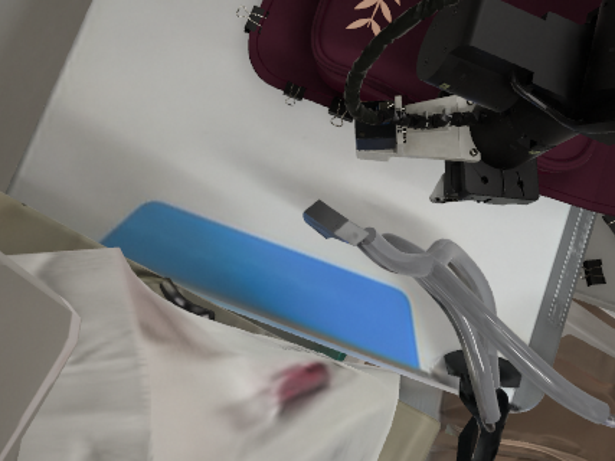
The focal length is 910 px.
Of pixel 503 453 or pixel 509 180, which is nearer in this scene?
pixel 509 180

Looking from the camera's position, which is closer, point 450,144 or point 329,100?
point 450,144

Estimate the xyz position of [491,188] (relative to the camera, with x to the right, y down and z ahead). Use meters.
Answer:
(0.136, -0.031, 0.675)

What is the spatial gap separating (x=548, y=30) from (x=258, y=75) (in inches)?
14.23

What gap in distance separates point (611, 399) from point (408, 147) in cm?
48.6

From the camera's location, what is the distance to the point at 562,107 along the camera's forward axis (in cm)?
58.6

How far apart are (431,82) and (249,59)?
1.052ft

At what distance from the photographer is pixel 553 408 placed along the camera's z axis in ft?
3.20

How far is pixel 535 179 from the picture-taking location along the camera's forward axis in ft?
2.27

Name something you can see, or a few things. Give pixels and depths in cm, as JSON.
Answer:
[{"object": "clamp holder", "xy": [465, 298], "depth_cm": 62.2}, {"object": "black binder clip", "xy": [337, 108], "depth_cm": 86.2}]

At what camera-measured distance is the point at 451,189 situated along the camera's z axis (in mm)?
685

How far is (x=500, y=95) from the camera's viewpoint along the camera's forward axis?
586mm

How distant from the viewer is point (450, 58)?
0.57 metres

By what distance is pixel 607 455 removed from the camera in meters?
0.95

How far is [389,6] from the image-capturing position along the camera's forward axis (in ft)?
2.67

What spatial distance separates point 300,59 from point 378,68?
0.323 ft

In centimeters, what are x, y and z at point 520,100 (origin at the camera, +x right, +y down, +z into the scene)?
(14.4, -8.8, 61.6)

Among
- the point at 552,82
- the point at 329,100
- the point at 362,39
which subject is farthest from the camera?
the point at 329,100
